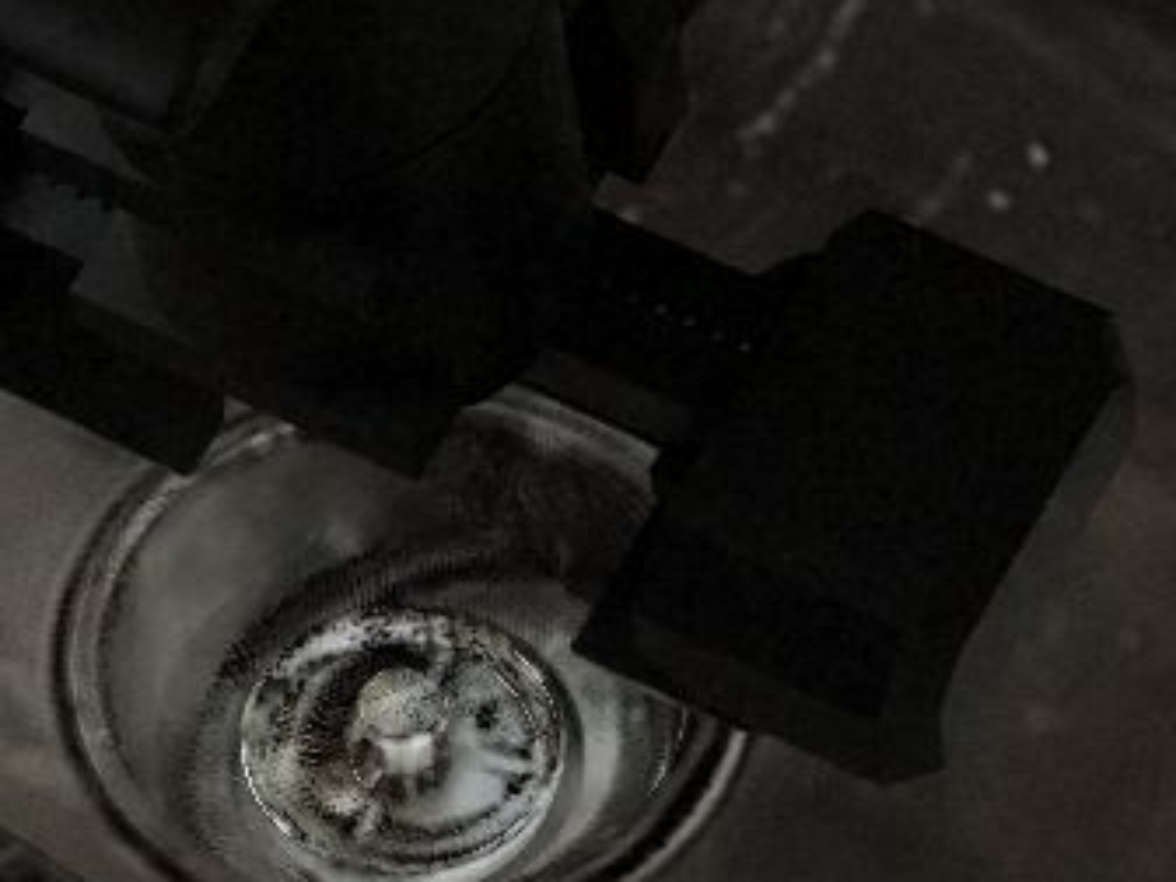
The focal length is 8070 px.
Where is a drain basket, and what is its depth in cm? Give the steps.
Pixel: (365, 761)
Edges: (238, 750), (566, 750)
Apparent size = 566 - 238 = 328 px
True size ≈ 4.5 cm
Depth = focal length * true size / apparent size = 8070 * 4.5 / 328 = 110.7 cm
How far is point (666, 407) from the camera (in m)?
0.98
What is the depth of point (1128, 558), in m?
1.09
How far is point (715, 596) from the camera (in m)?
0.97
